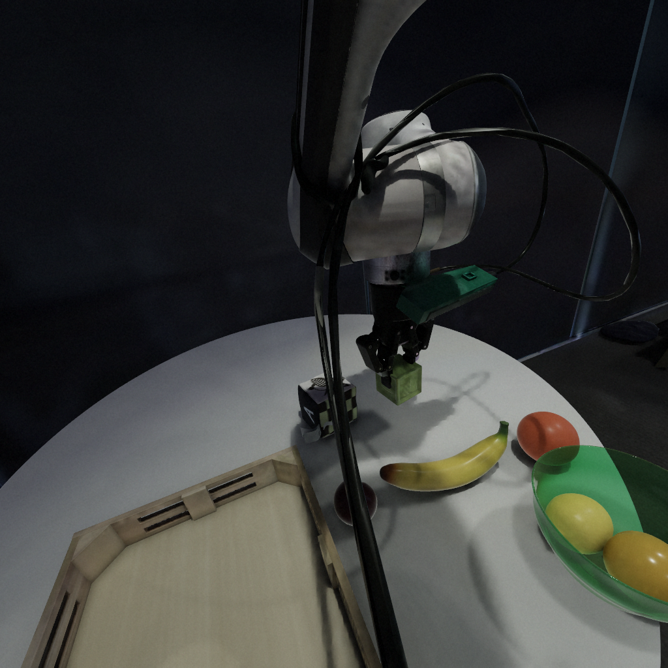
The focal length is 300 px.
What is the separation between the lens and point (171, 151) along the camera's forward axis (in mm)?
873

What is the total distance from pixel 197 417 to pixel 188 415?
26mm

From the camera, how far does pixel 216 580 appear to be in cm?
33.4

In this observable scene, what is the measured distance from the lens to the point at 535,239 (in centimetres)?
155.2

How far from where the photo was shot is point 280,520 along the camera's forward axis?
15.26 inches

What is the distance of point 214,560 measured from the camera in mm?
354

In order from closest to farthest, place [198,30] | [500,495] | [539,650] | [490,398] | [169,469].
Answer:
[539,650] < [500,495] < [169,469] < [490,398] < [198,30]

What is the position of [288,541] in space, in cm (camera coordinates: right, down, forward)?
(-5.6, 25.5, 36.2)

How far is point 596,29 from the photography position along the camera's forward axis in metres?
1.231

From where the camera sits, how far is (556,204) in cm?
151.4

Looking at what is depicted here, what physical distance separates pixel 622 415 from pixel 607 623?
158.8 cm

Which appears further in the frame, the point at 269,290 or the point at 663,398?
the point at 663,398

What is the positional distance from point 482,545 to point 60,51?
131.3 cm

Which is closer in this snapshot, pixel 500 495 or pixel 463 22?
pixel 500 495

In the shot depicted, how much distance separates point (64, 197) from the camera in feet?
2.705

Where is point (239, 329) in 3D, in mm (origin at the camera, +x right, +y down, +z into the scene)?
(-366, -16, 1149)

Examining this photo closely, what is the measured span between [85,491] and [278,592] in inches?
14.83
